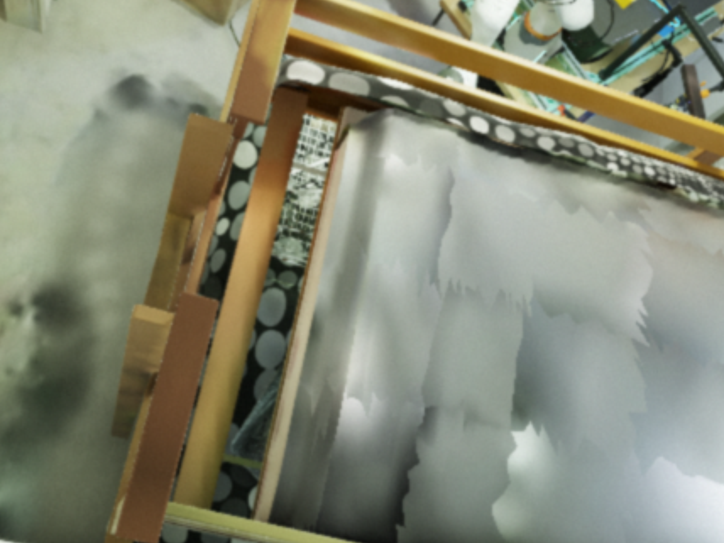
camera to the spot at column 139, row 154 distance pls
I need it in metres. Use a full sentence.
The spot at column 139, row 154 lies at roughly 3.39m from the camera.
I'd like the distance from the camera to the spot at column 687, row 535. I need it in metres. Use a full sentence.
The spot at column 687, row 535 lies at roughly 1.71m from the camera.
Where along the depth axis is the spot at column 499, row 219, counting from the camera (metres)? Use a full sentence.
The spot at column 499, row 219 has a depth from the camera of 1.79m.
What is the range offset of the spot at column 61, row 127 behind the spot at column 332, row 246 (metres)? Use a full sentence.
The distance from the camera to the spot at column 61, row 127 minus the distance to the spot at column 332, row 246 comes out to 1.60m.
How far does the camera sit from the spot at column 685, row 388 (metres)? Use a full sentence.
Seen from the camera, the spot at column 685, row 388 lies at a depth of 1.80m.
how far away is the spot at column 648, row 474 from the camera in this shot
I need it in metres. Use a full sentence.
In this image, the depth of the spot at column 648, row 474 is roughly 1.72m.
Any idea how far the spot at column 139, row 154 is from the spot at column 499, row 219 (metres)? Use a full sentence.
The spot at column 499, row 219 lies at a distance from the spot at column 139, row 154 of about 2.00m.
